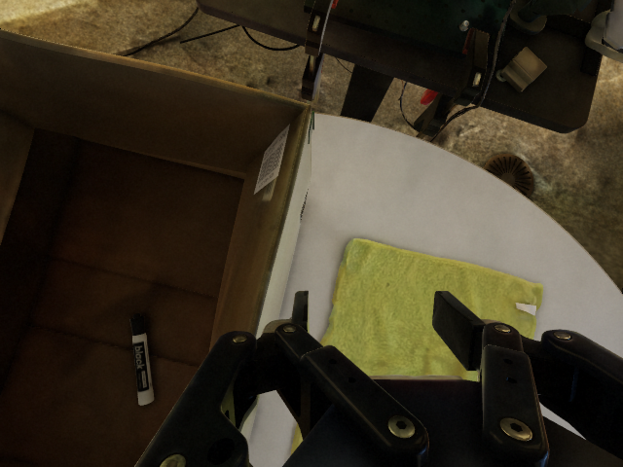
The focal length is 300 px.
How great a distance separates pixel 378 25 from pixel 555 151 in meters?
1.24

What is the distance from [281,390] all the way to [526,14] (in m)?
0.58

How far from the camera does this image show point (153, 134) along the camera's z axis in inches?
12.17

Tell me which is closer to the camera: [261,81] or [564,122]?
[564,122]

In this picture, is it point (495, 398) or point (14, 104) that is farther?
point (14, 104)

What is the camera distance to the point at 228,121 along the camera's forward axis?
0.813 feet

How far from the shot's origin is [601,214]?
123.6 centimetres

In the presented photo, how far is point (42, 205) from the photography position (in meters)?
0.40

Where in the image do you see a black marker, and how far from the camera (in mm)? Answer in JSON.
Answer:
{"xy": [142, 346], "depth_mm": 407}

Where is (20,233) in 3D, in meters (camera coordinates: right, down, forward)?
(-0.371, -0.001, 0.381)

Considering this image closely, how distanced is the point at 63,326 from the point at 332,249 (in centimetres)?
39.9

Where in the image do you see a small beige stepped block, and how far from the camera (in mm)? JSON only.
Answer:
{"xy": [520, 72], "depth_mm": 436}

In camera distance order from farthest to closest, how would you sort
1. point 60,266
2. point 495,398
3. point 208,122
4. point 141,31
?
1. point 141,31
2. point 60,266
3. point 208,122
4. point 495,398

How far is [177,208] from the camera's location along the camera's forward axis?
1.450ft

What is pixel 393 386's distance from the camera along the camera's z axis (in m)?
0.09

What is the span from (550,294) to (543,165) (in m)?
1.05

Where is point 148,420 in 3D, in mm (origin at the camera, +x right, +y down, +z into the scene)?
(-225, 258, 411)

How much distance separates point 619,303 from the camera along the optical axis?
0.47m

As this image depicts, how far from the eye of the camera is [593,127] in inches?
50.03
